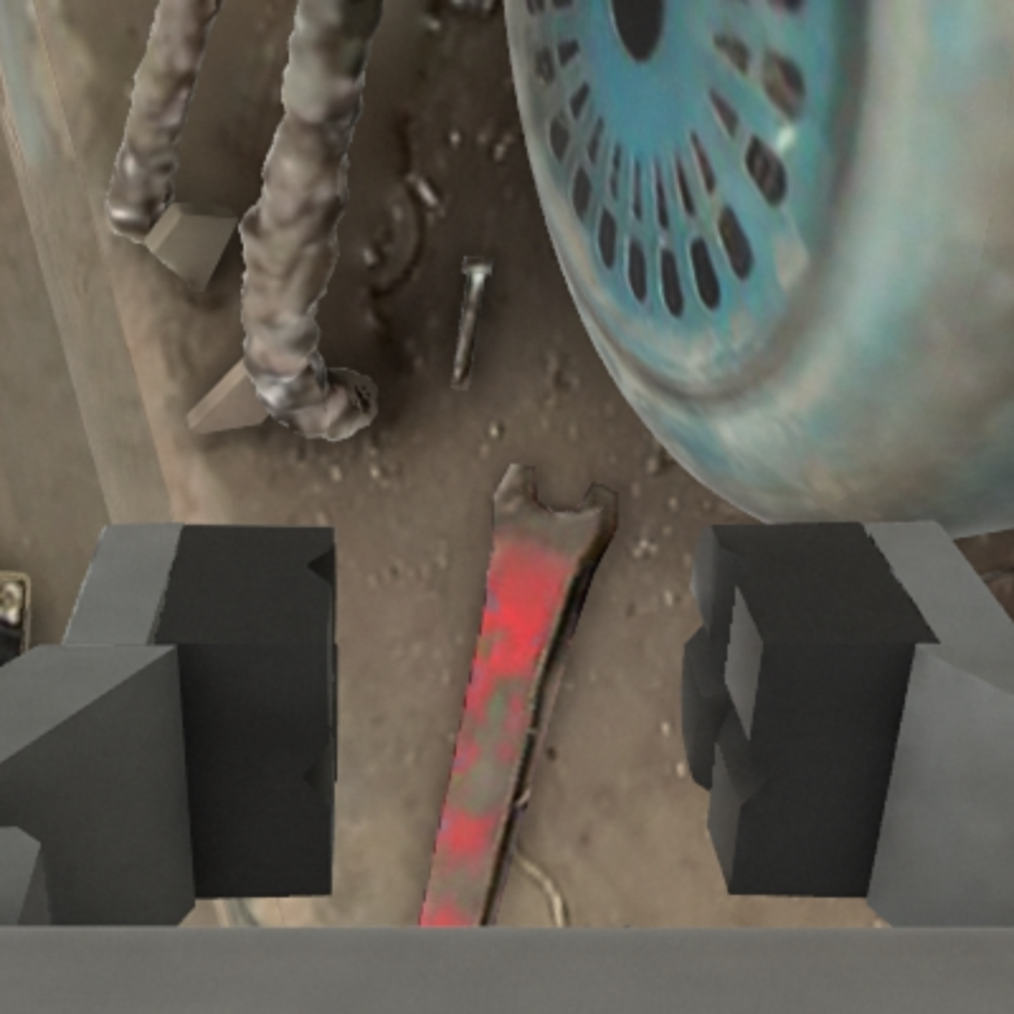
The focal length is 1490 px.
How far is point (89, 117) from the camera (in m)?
0.394
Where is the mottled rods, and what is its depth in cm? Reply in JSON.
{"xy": [287, 229], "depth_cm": 33.8}
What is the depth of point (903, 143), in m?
0.221
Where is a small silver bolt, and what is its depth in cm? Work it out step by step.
Position in the image: (480, 264)
Edge pixels: (453, 387), (479, 256)
Size in pixels = sqrt((479 - 453)^2 + (387 - 256)^2) = 134 px
True size ≈ 3.6 cm
Distance = focal length * true size / size in pixels = 1490 * 3.6 / 134 = 40.0 cm
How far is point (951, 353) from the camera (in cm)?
23.3
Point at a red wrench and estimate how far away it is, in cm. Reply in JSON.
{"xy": [556, 551], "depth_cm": 41.4}
